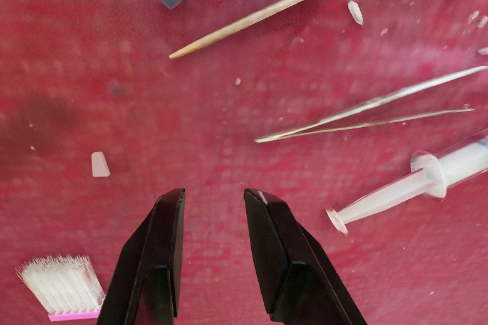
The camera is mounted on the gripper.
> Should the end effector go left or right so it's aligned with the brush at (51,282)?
left
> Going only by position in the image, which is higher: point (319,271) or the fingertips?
the fingertips
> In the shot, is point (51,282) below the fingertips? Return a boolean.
true
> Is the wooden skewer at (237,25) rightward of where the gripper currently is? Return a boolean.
true
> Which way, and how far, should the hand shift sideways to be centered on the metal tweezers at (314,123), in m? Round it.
right by 0.06 m
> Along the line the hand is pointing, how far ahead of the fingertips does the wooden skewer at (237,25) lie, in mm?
42 mm
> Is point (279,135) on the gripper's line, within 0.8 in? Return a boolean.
false
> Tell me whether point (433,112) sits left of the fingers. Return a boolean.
false
